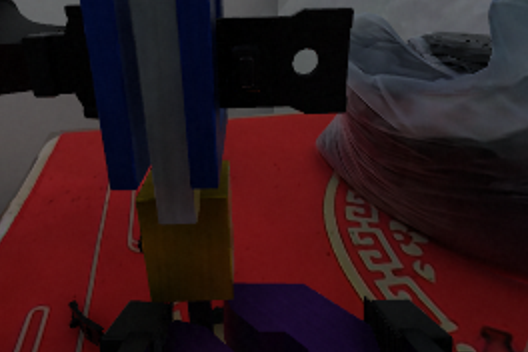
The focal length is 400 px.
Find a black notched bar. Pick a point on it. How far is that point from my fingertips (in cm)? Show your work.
Where the fingertips would meet: pixel (267, 335), depth: about 8.2 cm
Black notched bar: pixel (245, 51), depth: about 5.6 cm
Ahead = object depth - fingertip depth = 5.6 - 8.2 = -2.6 cm
Right of the fingertips: about -0.5 cm
Down from the fingertips: about -5.2 cm
Total distance = sqrt(ahead^2 + right^2 + down^2) = sqrt((-2.6)^2 + (-0.5)^2 + (-5.2)^2) = 5.8 cm
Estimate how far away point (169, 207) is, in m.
0.060
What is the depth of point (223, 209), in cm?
6.7
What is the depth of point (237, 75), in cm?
5.7
